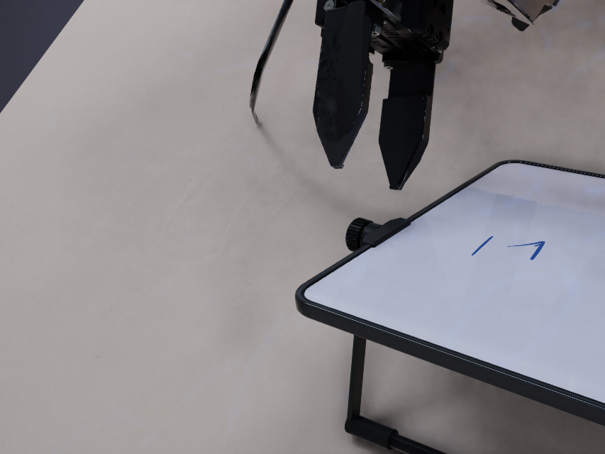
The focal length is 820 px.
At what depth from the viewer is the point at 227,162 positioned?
62.1cm

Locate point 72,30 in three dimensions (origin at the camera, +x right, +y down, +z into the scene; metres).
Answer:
(-0.234, -0.200, 0.841)

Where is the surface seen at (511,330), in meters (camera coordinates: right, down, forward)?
(0.082, 0.041, 0.322)

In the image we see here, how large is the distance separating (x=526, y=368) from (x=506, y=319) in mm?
35

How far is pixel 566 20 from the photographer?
54.4 centimetres

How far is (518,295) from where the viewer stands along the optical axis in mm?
346

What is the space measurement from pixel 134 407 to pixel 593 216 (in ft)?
1.007

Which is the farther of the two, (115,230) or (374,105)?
(115,230)

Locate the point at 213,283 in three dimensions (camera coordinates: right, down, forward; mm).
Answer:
(-60, 38, 559)

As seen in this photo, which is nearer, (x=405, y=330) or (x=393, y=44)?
(x=405, y=330)

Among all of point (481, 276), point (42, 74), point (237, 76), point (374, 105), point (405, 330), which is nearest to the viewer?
point (405, 330)

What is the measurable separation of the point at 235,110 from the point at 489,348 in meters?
0.387

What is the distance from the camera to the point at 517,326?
32.4 cm

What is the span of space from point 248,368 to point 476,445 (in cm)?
15.4

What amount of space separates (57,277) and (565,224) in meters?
0.398

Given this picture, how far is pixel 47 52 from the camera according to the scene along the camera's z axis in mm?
839

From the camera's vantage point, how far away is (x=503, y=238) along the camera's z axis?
0.397 m

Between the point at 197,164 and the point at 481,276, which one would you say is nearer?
the point at 481,276

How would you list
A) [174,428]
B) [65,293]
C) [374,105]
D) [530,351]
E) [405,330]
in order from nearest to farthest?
[530,351]
[405,330]
[174,428]
[374,105]
[65,293]

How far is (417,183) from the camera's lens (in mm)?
525

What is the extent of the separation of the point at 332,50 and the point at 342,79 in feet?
0.057

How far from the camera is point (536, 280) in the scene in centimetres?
35.7

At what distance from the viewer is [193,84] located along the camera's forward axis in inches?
27.41
